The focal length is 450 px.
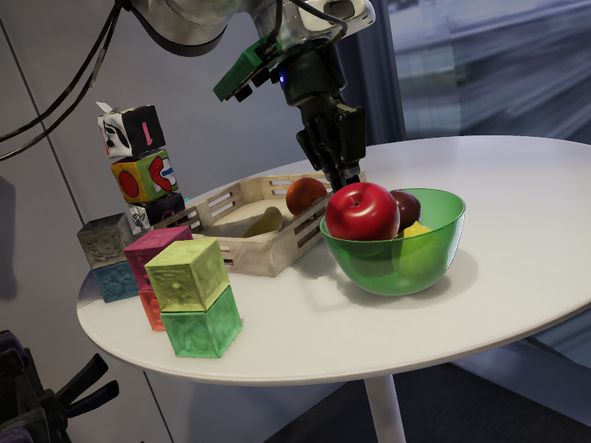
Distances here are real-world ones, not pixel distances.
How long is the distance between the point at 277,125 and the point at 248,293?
1.076m

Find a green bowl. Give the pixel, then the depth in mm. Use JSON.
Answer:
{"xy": [406, 256], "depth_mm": 416}

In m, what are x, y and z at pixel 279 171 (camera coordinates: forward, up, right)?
(1.171, 0.133, -0.041)

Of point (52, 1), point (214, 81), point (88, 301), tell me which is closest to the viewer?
point (88, 301)

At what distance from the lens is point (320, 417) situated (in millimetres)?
1775

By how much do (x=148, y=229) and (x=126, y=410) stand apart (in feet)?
3.005

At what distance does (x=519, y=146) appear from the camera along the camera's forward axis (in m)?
0.885

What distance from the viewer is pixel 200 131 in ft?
4.586

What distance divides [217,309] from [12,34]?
1.042 metres

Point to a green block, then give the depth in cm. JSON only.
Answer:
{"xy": [215, 326], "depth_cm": 44.1}

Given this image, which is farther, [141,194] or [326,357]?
[141,194]

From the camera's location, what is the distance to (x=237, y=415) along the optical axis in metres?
1.641

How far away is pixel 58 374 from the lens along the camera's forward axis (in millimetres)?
1262

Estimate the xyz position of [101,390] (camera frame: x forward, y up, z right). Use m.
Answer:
(0.641, -0.243, -0.279)

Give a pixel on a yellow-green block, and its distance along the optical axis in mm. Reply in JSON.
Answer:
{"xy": [171, 274], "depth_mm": 420}

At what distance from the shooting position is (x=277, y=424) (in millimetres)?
1751

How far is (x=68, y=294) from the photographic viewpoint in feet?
4.087

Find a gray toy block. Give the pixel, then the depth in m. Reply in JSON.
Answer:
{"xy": [98, 234], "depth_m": 0.596}

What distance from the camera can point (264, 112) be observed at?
1.512 m

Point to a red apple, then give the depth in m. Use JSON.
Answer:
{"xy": [370, 204], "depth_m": 0.426}

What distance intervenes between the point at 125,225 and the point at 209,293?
26.7 centimetres

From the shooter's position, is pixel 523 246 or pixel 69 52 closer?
pixel 523 246
